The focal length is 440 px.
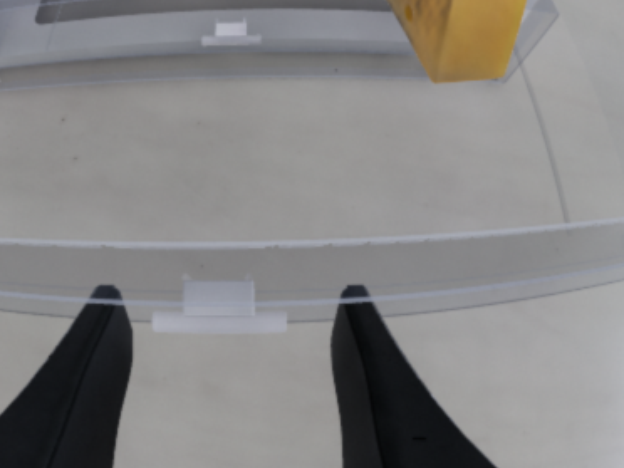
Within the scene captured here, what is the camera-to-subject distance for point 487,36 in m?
0.129

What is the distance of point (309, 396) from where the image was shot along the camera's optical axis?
0.642ft

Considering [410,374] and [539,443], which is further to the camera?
[539,443]

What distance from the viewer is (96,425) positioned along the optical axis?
79 millimetres

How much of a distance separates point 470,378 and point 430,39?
0.160 metres

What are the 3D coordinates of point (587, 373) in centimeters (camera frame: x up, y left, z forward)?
(-8.4, -15.9, 21.4)

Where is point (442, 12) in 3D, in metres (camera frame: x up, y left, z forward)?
(0.066, -0.042, 0.120)

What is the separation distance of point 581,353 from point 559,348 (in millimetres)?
17

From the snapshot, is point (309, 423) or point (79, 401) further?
point (309, 423)

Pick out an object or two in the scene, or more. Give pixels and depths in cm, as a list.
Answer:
- yellow block (473, 32): 12.7 cm

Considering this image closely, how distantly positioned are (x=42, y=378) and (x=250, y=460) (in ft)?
0.459

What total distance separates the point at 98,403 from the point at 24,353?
0.140 meters

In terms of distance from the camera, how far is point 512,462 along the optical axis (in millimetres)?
198

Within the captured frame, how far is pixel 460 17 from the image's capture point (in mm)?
121

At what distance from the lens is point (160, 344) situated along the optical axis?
0.193 m

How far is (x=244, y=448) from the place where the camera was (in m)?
0.186

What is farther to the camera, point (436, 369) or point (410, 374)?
point (436, 369)

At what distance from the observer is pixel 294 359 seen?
19.9 centimetres
